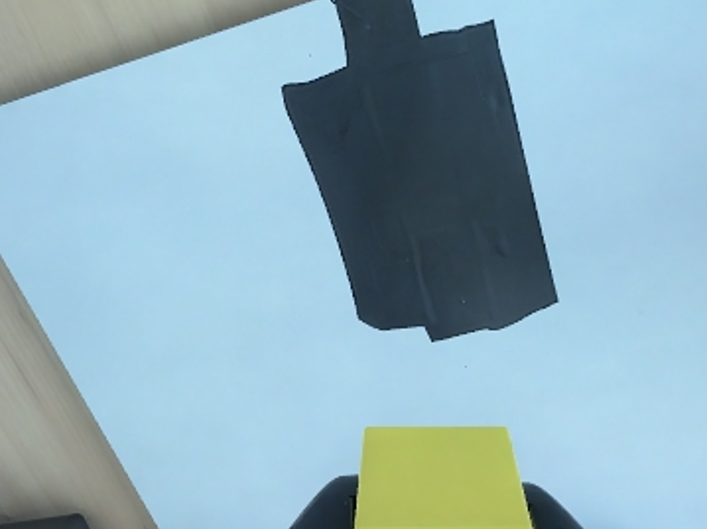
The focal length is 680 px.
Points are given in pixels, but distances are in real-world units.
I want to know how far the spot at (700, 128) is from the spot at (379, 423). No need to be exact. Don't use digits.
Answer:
twelve centimetres
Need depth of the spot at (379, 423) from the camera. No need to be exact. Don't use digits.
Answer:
twenty centimetres
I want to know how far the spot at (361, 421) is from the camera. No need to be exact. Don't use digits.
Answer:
twenty centimetres
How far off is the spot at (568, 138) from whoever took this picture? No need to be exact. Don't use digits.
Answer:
sixteen centimetres
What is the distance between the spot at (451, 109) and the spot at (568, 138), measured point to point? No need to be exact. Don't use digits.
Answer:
three centimetres
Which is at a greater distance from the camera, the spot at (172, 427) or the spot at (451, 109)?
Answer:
the spot at (172, 427)
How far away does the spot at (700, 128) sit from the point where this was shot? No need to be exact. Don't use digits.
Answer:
fifteen centimetres
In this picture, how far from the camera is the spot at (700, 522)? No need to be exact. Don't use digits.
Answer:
twenty centimetres
